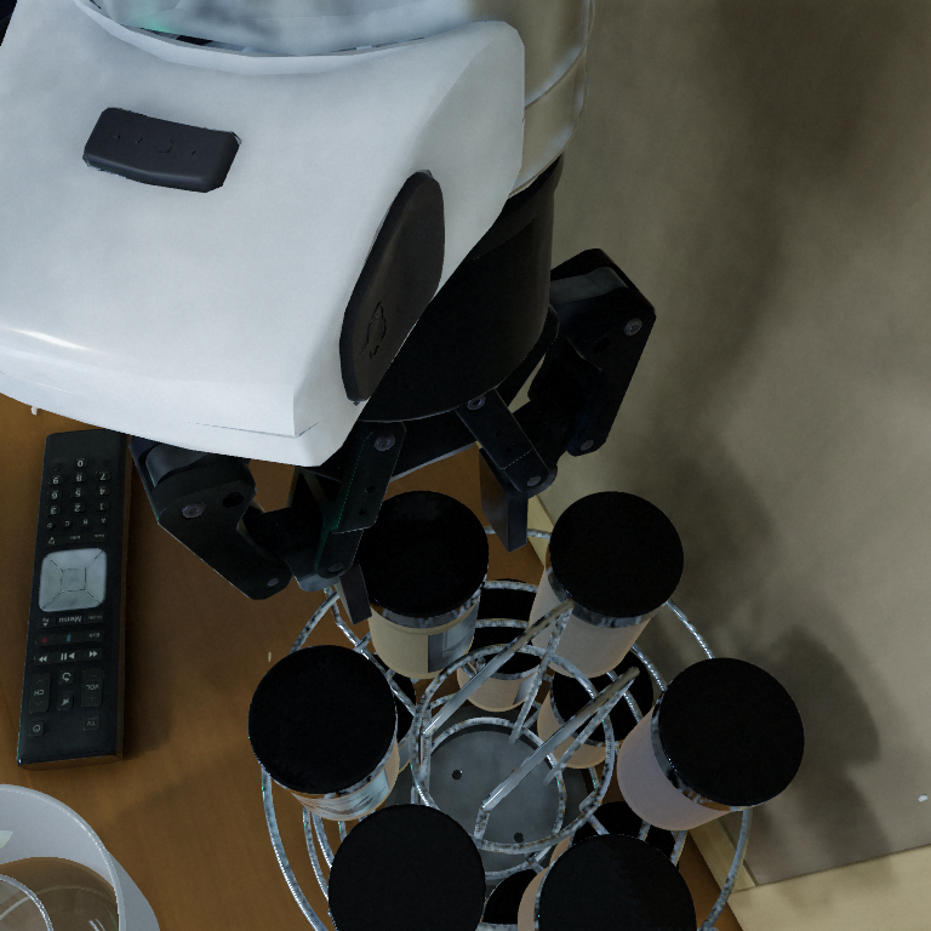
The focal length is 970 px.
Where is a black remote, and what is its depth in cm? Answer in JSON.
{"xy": [67, 629], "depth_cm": 51.4}
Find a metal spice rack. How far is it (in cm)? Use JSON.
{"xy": [513, 801], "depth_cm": 49.9}
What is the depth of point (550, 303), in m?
0.25
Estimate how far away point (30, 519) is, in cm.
56.9
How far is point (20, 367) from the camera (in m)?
0.13
